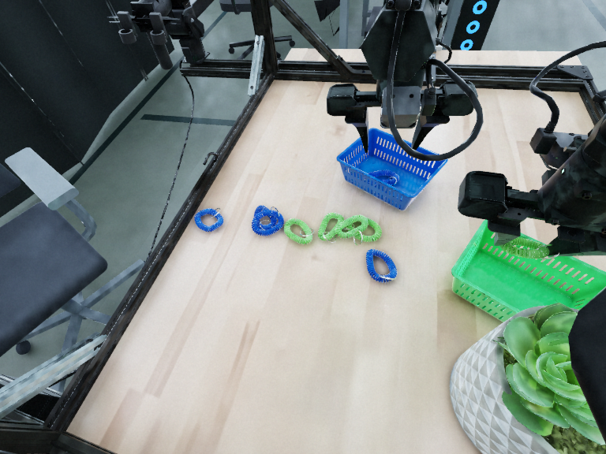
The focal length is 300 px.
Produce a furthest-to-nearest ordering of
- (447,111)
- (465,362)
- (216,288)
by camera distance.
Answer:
(216,288) > (447,111) > (465,362)

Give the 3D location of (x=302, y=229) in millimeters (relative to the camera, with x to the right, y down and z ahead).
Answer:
(-2, 4, 510)

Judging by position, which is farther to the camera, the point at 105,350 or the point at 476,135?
the point at 105,350

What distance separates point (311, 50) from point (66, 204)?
96.1 centimetres

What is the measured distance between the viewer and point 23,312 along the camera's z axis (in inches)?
32.89

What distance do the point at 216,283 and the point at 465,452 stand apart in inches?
14.75

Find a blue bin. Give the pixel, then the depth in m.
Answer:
(397, 199), 0.497 m

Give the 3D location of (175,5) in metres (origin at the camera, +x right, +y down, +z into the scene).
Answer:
(-0.333, -0.576, 0.756)

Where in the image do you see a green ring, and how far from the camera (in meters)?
(543, 252), 0.350 meters

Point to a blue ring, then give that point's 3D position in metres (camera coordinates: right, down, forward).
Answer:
(198, 214), at (-0.195, -0.023, 0.540)

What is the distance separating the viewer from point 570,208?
0.268 meters

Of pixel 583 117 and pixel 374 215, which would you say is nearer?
pixel 374 215

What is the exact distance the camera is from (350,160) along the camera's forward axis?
0.560 meters

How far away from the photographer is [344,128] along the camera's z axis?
2.210ft

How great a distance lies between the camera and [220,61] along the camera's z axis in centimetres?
88.6

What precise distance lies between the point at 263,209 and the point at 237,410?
0.313 metres

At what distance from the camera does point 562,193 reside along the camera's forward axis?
26.8cm

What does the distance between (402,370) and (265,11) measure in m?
0.793

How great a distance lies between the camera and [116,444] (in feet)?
1.135

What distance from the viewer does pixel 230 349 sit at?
15.87 inches
